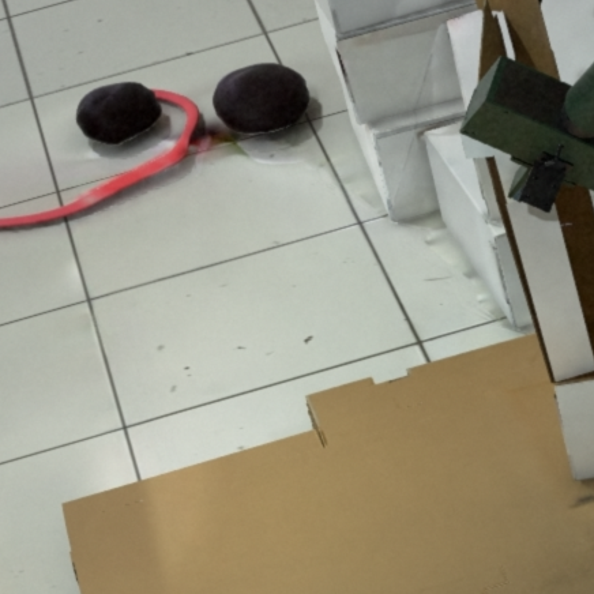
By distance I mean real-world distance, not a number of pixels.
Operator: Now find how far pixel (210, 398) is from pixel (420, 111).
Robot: ~44 centimetres
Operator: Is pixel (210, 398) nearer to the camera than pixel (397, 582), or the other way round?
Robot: pixel (397, 582)
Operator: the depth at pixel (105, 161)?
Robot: ~368 centimetres
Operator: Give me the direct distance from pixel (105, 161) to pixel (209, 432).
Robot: ~72 centimetres
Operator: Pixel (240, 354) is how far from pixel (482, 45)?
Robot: ~59 centimetres
